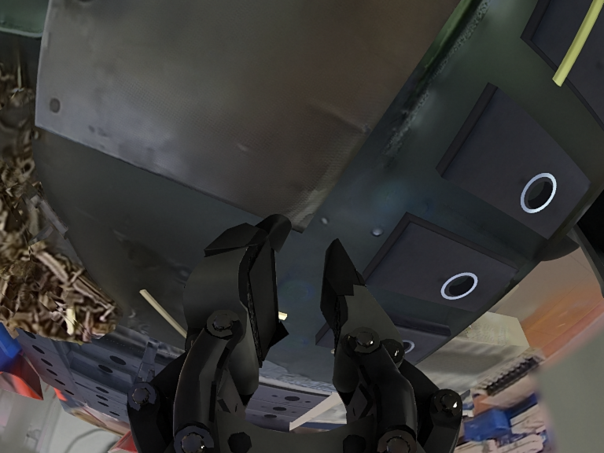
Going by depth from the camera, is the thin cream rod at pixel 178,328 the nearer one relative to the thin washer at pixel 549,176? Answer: nope
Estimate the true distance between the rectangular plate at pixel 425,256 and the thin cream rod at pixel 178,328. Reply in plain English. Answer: 7.7 inches
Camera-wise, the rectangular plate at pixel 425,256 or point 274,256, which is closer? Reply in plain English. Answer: That's point 274,256.
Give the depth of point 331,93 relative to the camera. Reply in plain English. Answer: Close to 4.0 inches.
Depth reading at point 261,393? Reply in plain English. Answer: Close to 12.7 inches.
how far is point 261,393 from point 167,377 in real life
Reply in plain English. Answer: 11.3 inches
